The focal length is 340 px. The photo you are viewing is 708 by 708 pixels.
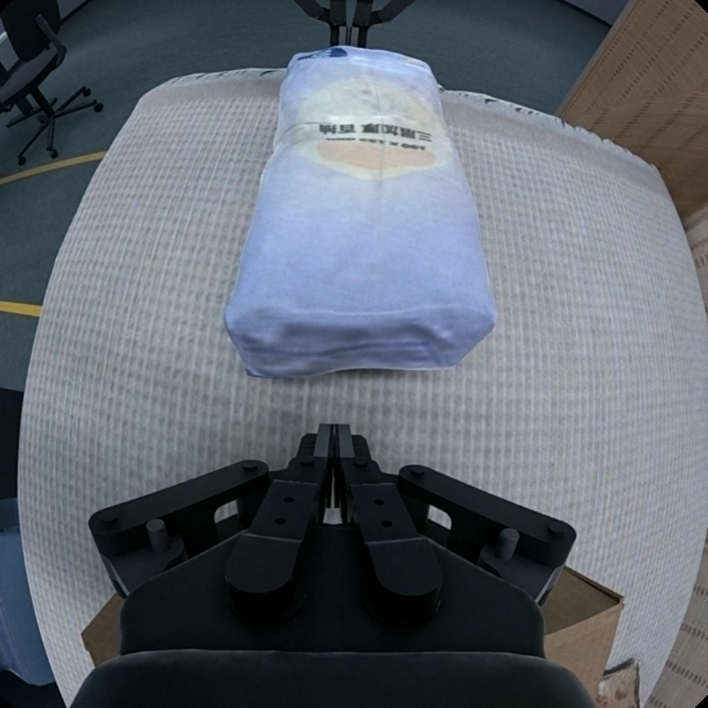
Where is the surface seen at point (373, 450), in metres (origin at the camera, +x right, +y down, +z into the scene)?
(0.012, 0.060, 0.205)

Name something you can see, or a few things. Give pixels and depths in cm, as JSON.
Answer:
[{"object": "wipes pack", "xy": [388, 278], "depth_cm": 12.3}]

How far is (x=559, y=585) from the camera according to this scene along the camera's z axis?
12.6cm

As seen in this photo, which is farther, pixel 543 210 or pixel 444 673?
pixel 543 210

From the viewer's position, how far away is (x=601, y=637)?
0.291 feet

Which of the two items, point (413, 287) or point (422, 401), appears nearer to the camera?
point (413, 287)

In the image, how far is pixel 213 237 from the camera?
22.8 cm

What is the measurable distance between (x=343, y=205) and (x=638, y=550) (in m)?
0.365

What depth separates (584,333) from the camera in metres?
0.233

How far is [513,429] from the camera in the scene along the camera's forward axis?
0.698ft

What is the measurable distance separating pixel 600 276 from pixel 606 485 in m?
0.182

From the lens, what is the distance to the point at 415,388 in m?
0.215

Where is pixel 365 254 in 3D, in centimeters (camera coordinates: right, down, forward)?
(0.4, -3.7, 12.3)

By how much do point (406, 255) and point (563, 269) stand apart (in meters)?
0.200

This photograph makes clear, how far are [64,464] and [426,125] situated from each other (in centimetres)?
33.1

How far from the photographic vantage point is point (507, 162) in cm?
26.5

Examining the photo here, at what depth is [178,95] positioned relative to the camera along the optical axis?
0.265 metres

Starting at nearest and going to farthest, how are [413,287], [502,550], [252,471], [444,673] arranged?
[444,673] < [502,550] < [252,471] < [413,287]
